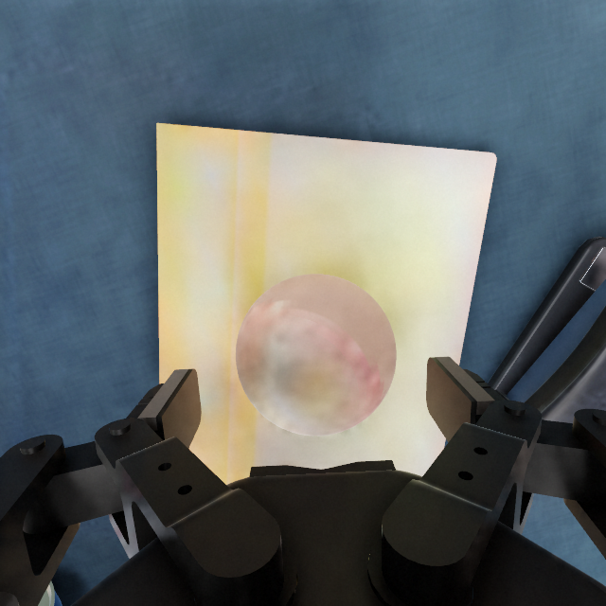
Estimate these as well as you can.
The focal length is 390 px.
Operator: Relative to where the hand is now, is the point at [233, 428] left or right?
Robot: left
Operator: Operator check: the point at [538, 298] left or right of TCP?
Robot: right
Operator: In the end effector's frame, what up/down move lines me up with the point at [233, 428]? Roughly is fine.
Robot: down 4 cm
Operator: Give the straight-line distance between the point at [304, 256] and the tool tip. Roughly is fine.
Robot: 6 cm
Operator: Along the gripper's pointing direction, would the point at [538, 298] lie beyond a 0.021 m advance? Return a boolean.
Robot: true
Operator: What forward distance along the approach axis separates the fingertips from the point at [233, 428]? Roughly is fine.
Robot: 4 cm
